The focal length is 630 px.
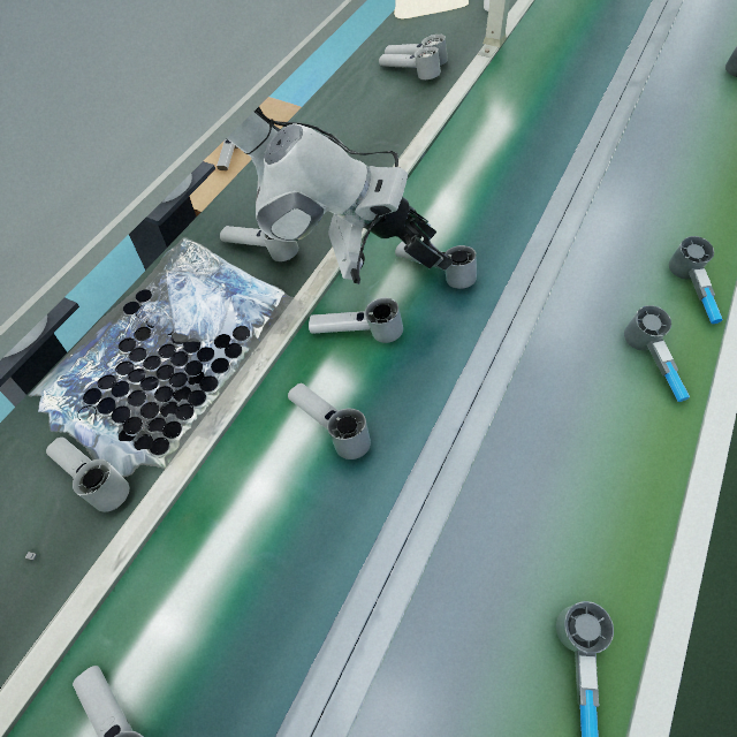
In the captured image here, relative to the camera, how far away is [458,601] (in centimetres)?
83.1

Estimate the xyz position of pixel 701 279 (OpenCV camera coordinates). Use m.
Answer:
(0.579, -0.155, 1.094)

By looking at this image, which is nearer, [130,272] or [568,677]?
[568,677]

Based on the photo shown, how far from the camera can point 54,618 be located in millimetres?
828

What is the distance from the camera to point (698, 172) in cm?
130.9

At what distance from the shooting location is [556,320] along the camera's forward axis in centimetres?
109.6

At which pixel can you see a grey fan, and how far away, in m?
(463, 270), 1.103 m

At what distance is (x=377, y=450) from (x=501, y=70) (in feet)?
3.574

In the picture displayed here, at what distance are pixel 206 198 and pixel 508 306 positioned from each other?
1.060 m

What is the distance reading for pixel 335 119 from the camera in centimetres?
146.2

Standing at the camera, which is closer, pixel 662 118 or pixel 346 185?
pixel 346 185

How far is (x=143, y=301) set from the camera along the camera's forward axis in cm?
115.0

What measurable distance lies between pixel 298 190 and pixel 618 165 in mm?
772

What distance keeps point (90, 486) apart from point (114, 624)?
18.7 centimetres

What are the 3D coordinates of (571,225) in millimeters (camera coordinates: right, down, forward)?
(394, -278, 1221)

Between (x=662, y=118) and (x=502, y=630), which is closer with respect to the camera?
(x=502, y=630)

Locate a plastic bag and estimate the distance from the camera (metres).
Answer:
[182, 293], 1.059 metres

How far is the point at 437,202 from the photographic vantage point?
128.5 cm

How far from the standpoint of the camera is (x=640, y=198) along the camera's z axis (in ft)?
4.163
